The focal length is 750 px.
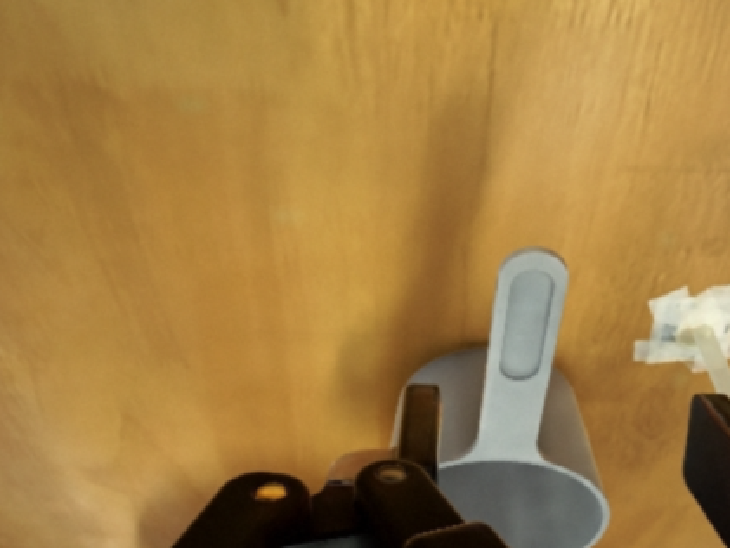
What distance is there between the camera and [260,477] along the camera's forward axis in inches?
4.66

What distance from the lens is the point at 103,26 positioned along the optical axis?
0.22 metres

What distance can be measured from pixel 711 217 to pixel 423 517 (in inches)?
7.20

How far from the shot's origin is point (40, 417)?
0.35 m

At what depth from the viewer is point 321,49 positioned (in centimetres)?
21.6

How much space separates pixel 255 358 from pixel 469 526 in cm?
22.0

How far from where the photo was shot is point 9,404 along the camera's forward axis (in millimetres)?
344

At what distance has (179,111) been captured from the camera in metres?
0.23

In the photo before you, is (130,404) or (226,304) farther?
(130,404)

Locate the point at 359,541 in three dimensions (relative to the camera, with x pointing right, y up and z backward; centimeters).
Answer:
(-0.1, -4.1, -11.4)

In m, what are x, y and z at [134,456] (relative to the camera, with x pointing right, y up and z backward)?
(-0.110, -0.087, -0.366)

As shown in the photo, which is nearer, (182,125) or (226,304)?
(182,125)

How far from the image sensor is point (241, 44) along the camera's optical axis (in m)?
0.22

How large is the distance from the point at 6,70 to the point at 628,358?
240mm

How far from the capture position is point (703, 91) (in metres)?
0.21

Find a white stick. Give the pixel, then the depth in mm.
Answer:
(708, 340), 271 mm

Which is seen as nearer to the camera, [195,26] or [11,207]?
[195,26]

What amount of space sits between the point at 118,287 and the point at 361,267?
0.09 metres
